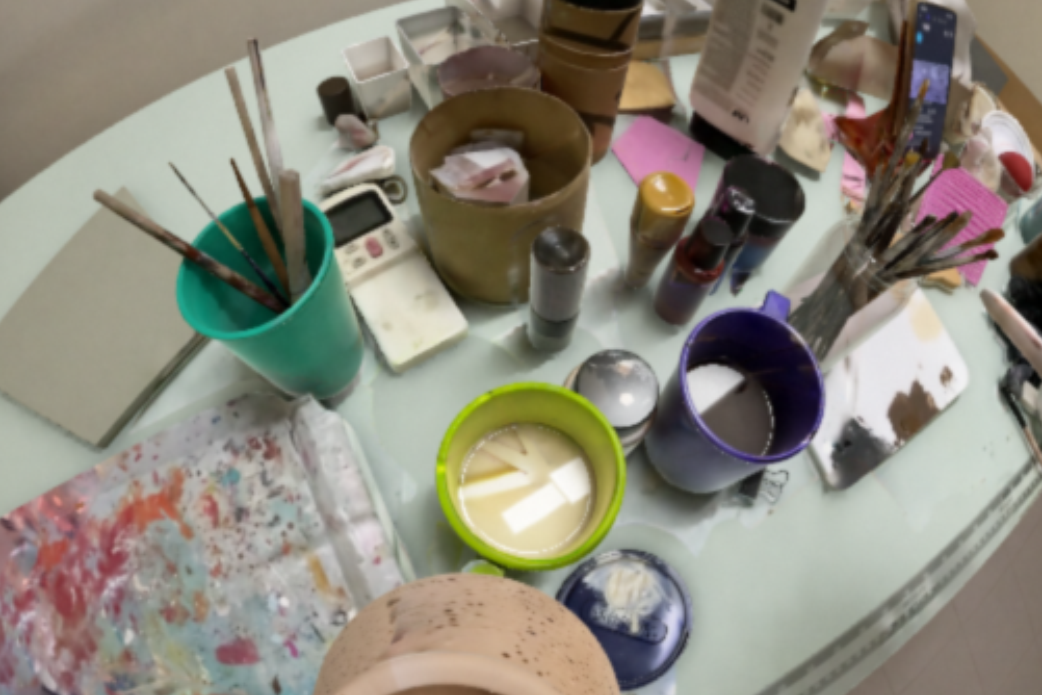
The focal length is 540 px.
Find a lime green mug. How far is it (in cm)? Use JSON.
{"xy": [535, 465], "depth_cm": 29.1}
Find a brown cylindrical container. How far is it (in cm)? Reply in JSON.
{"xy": [489, 259], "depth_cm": 31.8}
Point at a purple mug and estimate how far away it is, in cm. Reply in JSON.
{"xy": [745, 408], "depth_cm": 29.9}
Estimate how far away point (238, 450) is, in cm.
32.7
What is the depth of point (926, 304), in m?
0.363
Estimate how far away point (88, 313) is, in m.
0.364
